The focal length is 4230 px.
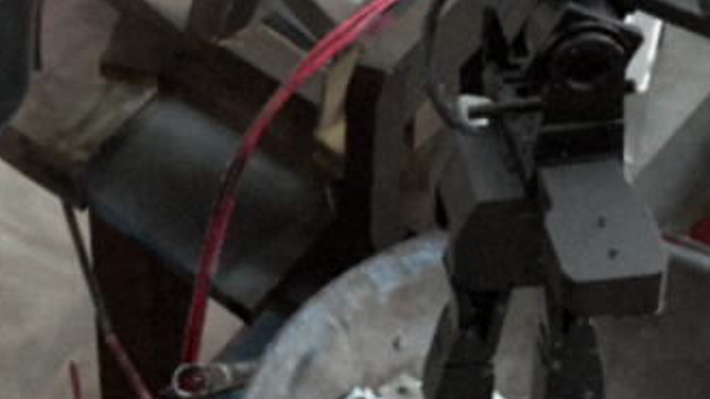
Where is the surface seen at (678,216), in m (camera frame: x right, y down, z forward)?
(0.174, 0.009, 2.273)

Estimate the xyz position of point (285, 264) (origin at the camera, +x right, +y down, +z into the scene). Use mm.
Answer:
(-37, 34, 2252)

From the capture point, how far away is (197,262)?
225.2 cm

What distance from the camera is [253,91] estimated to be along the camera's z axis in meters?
2.296

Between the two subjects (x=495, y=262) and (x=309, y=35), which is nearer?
(x=495, y=262)

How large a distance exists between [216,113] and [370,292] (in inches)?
7.58

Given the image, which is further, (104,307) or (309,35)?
(104,307)

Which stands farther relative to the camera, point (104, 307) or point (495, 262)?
point (104, 307)

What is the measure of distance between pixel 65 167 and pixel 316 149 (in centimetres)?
18.9

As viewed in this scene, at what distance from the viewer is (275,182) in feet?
7.490

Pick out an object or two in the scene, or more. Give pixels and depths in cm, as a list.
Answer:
- red cable (329, 46): 218.3 cm

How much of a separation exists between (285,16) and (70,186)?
6.44 inches

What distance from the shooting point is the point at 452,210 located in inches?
75.53

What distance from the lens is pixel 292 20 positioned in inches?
87.79

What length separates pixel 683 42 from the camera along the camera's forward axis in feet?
7.330

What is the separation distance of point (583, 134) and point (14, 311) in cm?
123.8

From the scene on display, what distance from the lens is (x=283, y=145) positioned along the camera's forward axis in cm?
227.9

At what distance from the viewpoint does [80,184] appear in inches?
90.04
